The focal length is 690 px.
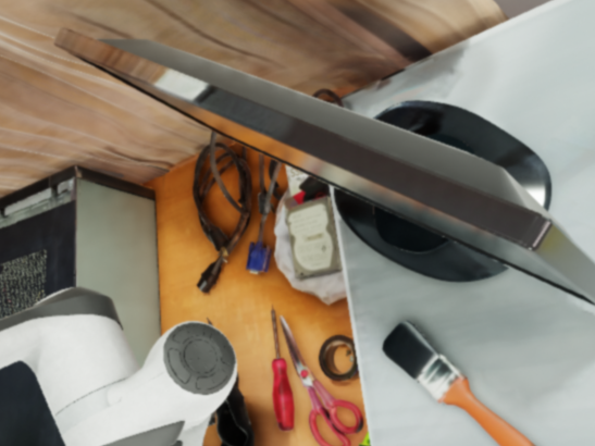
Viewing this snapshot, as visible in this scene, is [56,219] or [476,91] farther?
[56,219]

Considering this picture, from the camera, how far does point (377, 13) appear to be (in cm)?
73.2

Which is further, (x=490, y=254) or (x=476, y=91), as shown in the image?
(x=476, y=91)

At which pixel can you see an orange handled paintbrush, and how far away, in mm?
(419, 359), 753 mm

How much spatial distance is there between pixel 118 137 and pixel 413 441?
58.9cm

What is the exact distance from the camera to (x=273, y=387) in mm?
948

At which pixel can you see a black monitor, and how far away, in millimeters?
(454, 209), 392 millimeters

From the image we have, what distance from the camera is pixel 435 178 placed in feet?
1.317

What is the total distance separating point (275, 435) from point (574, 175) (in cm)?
50.4

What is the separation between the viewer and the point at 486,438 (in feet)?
2.342

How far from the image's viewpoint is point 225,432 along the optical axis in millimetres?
978

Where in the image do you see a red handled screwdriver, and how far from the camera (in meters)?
[280, 388], 0.940 meters

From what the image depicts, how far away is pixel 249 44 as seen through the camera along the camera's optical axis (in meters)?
0.806

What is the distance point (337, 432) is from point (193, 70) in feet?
1.755

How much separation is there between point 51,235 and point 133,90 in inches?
11.37

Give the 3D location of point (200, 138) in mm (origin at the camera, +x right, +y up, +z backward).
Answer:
(-154, 132, -1081)

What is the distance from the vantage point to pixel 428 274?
0.774 meters

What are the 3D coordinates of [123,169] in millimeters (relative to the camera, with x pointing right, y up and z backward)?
(-300, 94, -1163)

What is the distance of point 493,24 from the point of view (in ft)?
2.679

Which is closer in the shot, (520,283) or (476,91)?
(520,283)
